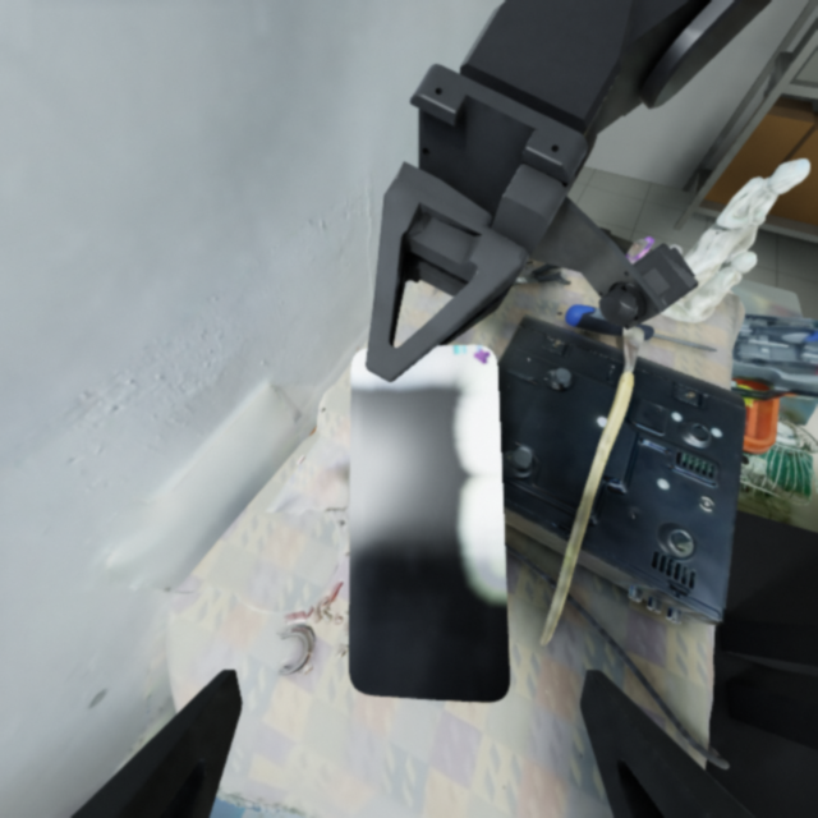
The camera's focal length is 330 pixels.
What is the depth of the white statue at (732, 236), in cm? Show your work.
Real span ≈ 5.3 cm
Edge pixels: (715, 222), (756, 255)
Span in pixels = sqrt((756 - 715)^2 + (255 - 222)^2) = 53 px
Distance = focal length * real span / span in pixels = 330 * 5.3 / 53 = 33.0 cm
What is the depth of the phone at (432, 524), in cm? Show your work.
Real span ≈ 7.0 cm
Edge pixels: (350, 524), (503, 524)
Span in pixels = 503 - 350 = 153 px
Distance = focal length * real span / span in pixels = 330 * 7.0 / 153 = 15.1 cm
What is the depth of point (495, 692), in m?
0.143
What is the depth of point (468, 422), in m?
0.152
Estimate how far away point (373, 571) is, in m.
0.149
